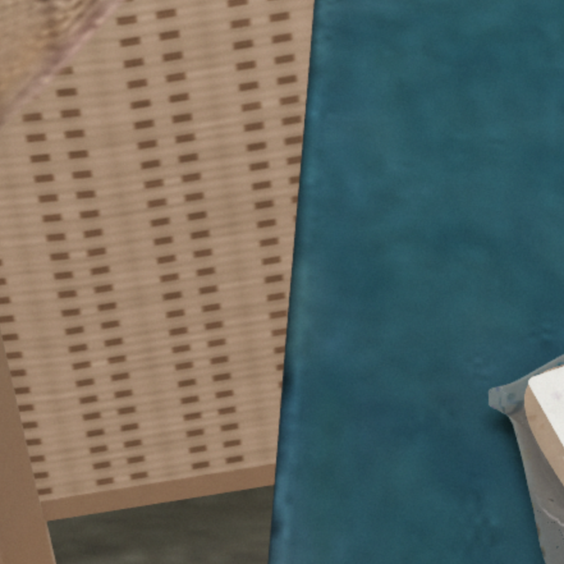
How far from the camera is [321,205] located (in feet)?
6.63

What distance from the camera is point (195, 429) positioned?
2.68 meters

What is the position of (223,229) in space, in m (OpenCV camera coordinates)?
(-0.035, -0.031, 2.511)

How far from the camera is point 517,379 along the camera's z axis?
6.404 feet

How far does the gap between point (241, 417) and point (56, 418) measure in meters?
0.12

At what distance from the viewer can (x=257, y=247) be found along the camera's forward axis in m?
2.53

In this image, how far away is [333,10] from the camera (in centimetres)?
208.8

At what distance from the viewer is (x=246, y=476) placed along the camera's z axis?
107.45 inches

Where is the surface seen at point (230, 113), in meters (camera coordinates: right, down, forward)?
(-0.029, -0.096, 2.421)

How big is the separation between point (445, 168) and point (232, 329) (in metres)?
0.59

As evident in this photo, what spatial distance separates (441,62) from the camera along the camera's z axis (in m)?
2.06

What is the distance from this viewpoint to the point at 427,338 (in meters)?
1.97

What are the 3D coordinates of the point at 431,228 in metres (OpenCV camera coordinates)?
(0.071, -0.025, 2.006)

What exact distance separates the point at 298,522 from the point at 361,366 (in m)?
0.09

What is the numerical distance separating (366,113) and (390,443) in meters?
0.19

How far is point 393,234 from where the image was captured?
2.01 m
